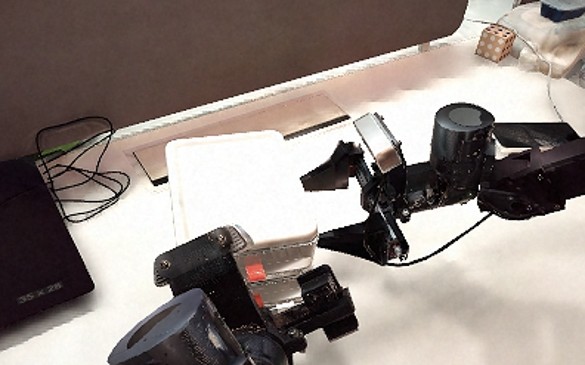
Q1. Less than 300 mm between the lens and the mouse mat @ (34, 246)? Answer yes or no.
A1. No.

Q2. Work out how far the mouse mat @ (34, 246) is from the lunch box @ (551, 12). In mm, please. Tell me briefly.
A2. About 1106 mm apart.

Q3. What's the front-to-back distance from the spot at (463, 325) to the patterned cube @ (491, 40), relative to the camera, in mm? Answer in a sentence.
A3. The patterned cube @ (491, 40) is farther by 494 mm.

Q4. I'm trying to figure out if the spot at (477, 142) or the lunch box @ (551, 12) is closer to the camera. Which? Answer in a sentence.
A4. The spot at (477, 142) is closest.

